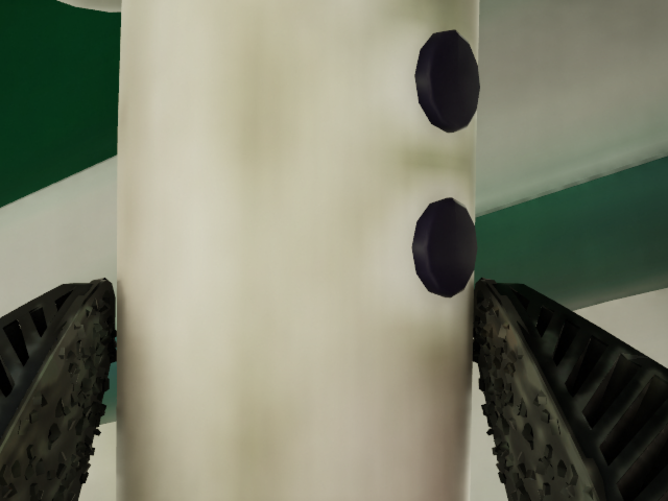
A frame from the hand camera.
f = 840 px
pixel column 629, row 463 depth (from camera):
0.067 m
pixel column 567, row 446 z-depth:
0.070 m
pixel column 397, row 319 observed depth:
0.077 m
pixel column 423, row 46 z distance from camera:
0.078 m
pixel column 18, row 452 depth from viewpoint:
0.070 m
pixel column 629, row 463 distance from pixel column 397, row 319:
0.023 m
